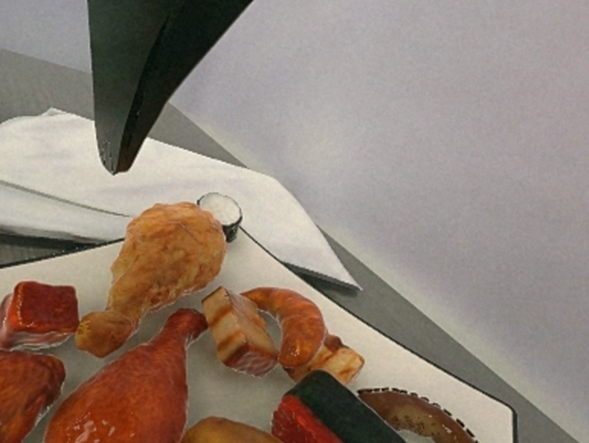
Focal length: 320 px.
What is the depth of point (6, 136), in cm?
23.5
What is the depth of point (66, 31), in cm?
64.5
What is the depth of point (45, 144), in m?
0.251
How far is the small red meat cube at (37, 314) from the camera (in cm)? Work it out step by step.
Actual span ~ 2.3 cm
Edges: (37, 281), (37, 348)
Span in the image = 348 - 281 = 67 px
Distance from the camera = focal length * actual span / span in the image = 320 * 2.3 / 67 = 11.0 cm
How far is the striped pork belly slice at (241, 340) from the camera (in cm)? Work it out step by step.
Actual span ~ 4.5 cm
Edges: (217, 288), (260, 378)
Span in the image = sqrt((260 - 217)**2 + (378 - 288)**2) = 100 px
Distance from the camera = focal length * actual span / span in the image = 320 * 4.5 / 100 = 14.4 cm
